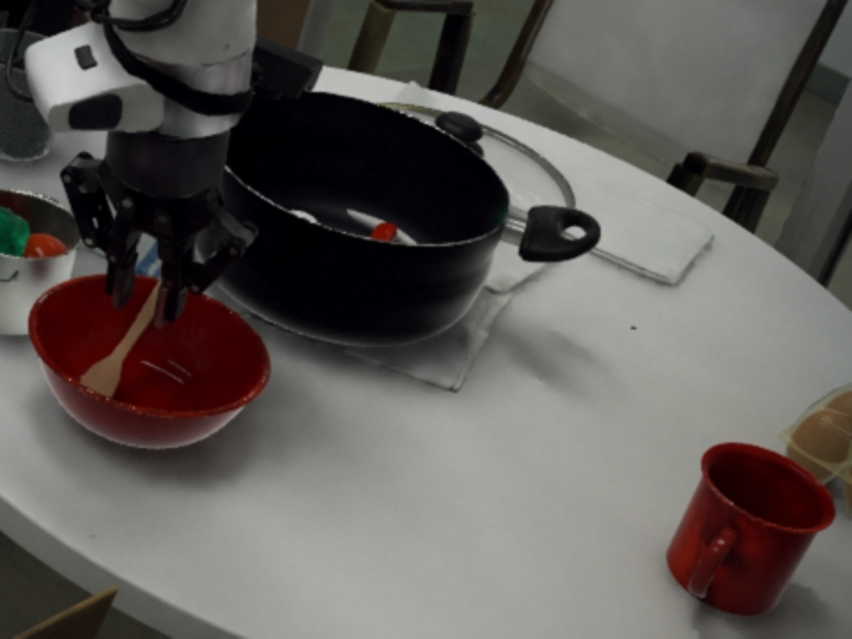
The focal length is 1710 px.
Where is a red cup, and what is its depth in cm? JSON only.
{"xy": [746, 524], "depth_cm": 108.6}
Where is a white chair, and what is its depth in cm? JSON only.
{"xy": [604, 11], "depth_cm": 258.0}
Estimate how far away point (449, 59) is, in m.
2.535
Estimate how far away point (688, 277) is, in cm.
154.0
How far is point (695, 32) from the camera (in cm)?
249.4
